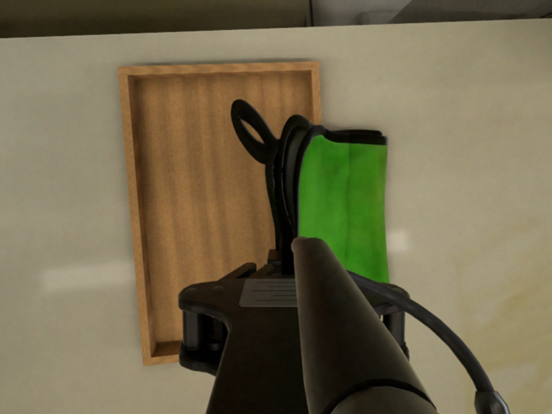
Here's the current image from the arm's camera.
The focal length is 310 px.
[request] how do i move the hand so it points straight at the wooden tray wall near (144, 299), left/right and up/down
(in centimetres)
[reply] left: 13.7 centimeters, down: 7.4 centimeters
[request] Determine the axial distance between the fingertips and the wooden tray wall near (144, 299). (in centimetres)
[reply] 10.6 centimeters
